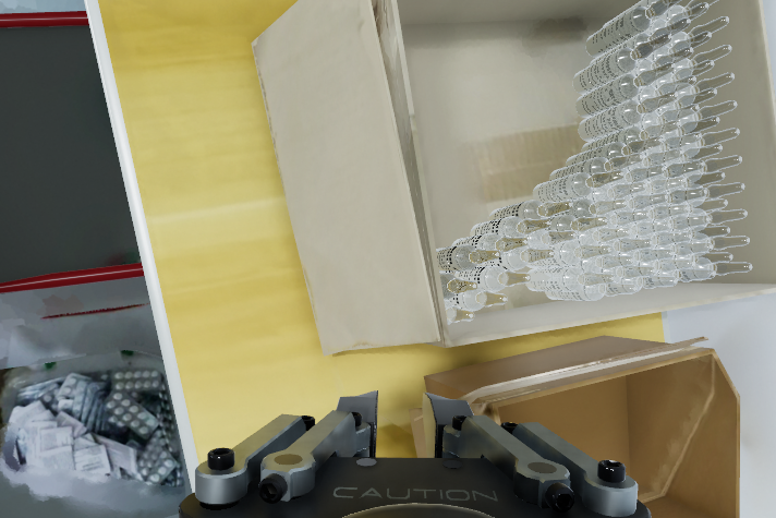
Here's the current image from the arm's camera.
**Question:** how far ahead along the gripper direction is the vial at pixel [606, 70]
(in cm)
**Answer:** 22.4 cm

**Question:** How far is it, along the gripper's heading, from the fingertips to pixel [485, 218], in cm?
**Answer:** 23.2 cm

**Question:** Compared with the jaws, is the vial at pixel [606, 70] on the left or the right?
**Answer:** Right

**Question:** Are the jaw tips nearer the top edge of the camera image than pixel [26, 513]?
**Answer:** Yes

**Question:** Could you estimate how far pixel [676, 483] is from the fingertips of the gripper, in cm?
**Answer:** 31.9 cm

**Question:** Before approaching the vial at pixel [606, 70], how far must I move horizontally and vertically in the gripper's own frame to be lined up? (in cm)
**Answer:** Right 15.2 cm / up 17.8 cm

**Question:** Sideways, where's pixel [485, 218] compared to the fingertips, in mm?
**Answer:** Right 69 mm

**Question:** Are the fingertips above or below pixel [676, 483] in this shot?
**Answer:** Above

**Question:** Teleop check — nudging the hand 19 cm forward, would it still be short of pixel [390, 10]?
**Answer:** No

